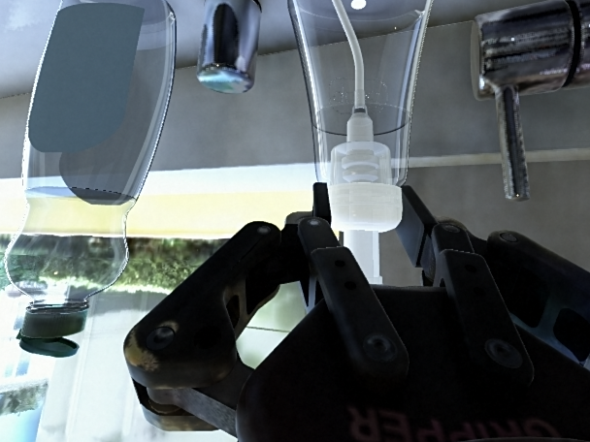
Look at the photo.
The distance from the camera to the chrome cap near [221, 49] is 19.4cm.
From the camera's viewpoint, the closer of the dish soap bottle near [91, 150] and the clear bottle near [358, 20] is the clear bottle.
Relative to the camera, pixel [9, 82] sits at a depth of 34.7cm.
